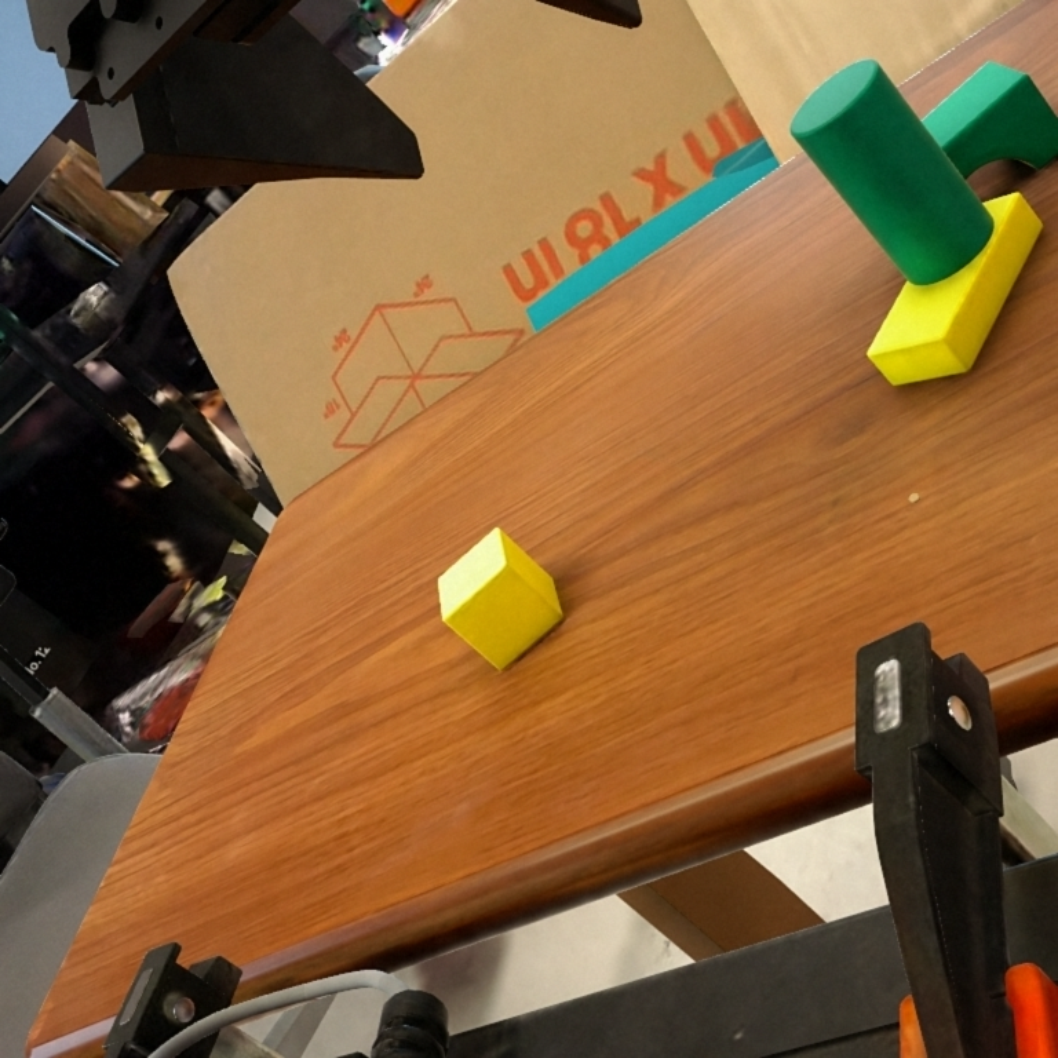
will need to grip the green cylinder, how wide is it
[millimetres] Return JSON.
=> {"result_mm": 30}
Estimate the physical length of the green cylinder from the picture. [millimetres] Return JSON.
=> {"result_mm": 66}
